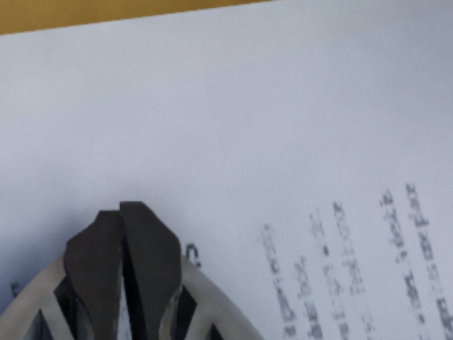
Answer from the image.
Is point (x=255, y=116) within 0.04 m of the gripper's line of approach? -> yep
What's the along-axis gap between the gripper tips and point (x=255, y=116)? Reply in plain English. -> Point (x=255, y=116) lies ahead of the gripper tips, along the gripper axis, by 2.6 cm.
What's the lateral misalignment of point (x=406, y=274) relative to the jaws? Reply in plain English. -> Seen from the wrist camera, point (x=406, y=274) is offset from the fingertips by 5.1 cm right.
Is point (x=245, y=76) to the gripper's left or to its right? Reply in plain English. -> Relative to the end effector, point (x=245, y=76) falls on the right.
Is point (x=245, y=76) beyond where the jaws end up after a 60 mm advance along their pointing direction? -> nope
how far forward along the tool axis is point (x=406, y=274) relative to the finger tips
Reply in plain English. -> Projected onto the approach axis, the distance from the fingertips to point (x=406, y=274) comes to 0.6 cm.
